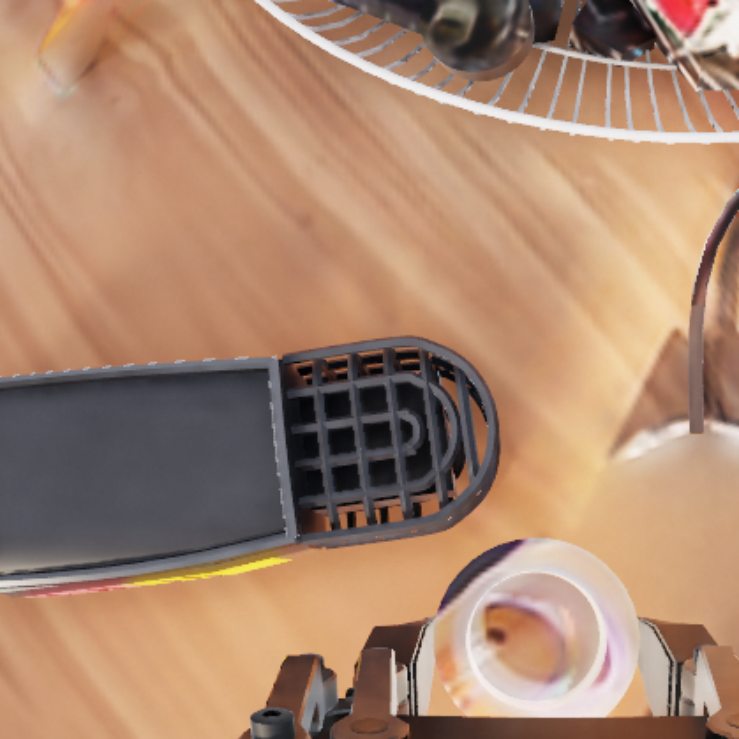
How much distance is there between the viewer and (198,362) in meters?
0.257

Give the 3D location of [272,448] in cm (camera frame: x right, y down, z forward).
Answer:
(-2.6, 2.1, 24.8)

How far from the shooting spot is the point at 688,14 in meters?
0.271

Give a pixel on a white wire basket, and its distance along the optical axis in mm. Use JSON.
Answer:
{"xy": [318, 39], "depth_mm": 268}

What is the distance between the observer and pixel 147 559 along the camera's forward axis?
24.8cm

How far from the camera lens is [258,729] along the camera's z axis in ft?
0.372

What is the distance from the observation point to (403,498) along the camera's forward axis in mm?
242

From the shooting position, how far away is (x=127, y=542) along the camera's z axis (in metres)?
0.248

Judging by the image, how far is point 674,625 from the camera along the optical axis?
0.185 metres

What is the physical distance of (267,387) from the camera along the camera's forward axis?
25.3cm

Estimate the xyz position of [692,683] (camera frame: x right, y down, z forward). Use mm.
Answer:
(57, 57, 151)

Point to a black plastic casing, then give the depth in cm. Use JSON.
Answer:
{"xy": [36, 478], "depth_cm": 25.6}
